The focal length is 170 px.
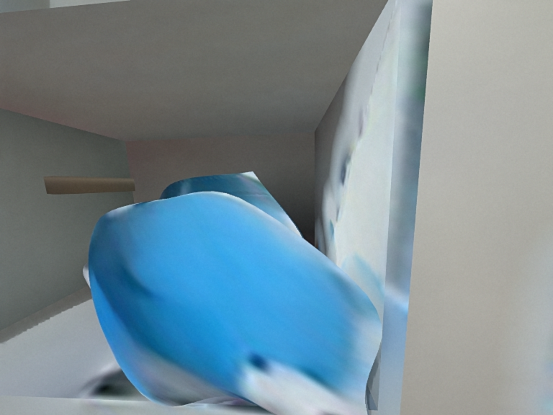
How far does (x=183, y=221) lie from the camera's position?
8.3 cm

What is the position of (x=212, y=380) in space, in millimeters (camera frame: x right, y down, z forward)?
(-31, 84, 82)

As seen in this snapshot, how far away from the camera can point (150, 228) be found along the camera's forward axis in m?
0.086

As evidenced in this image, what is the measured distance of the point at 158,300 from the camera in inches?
3.26

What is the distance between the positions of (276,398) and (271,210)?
4.24 inches

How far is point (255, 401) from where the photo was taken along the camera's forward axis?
0.079m

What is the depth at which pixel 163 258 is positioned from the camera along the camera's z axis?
8.2 cm

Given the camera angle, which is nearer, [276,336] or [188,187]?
[276,336]

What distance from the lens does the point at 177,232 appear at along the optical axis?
82 mm

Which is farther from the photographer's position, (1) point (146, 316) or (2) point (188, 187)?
(2) point (188, 187)

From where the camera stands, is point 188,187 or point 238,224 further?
point 188,187

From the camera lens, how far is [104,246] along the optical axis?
0.305 feet

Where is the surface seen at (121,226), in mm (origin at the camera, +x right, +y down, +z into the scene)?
(-83, 10, 91)

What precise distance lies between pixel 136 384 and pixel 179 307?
2.32 inches

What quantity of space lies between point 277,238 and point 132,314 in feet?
0.281

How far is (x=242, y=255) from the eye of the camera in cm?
7.6

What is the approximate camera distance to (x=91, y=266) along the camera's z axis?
9.7cm

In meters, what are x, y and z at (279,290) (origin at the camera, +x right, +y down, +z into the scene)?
(0.001, 0.036, 0.074)

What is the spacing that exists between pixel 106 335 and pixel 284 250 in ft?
0.379

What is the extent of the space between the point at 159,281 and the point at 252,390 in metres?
0.066
